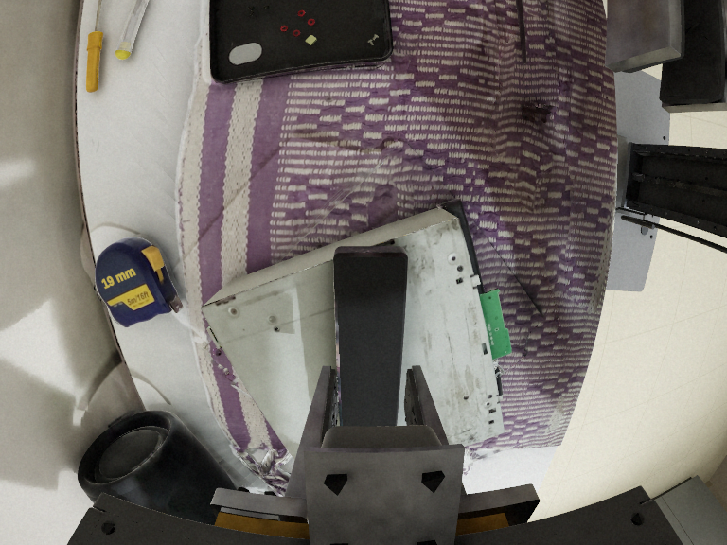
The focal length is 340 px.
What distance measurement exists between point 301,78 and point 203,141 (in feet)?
0.262

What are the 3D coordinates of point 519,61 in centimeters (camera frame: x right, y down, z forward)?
(10.9, -14.8, 18.9)

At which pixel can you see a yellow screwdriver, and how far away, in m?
(93, 45), 0.166 m

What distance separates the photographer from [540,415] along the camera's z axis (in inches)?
11.14

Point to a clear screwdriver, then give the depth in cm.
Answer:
[127, 35], 16.8 cm

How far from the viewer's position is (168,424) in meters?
0.253

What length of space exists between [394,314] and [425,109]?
134mm

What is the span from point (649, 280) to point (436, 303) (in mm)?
1360

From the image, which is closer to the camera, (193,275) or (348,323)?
(348,323)

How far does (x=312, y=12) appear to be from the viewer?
177mm

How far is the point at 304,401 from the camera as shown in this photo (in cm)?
21.5

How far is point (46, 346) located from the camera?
0.614ft

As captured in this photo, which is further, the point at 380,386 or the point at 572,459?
the point at 572,459

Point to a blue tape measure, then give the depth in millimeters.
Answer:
(131, 262), 202 millimeters

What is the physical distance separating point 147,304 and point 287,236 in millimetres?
117

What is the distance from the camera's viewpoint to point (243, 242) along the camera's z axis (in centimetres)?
23.0

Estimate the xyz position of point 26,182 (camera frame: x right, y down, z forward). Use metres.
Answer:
(-0.267, -0.072, 0.167)

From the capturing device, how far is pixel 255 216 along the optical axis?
0.734 feet

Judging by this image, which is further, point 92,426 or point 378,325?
point 92,426

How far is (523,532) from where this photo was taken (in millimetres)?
58
